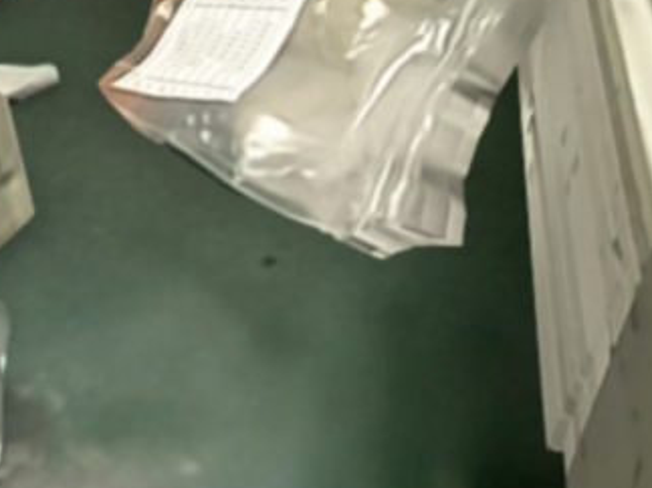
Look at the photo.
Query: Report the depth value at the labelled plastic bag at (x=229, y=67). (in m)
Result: Around 0.398 m.
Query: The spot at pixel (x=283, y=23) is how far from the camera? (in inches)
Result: Around 16.0 in.
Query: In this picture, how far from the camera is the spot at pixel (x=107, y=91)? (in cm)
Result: Around 40.5 cm.
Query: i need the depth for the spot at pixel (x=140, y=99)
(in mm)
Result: Around 405 mm.
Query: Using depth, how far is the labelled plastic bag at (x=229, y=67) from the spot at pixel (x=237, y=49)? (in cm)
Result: Around 1.2 cm.
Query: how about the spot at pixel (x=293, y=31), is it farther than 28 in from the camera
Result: Nope.
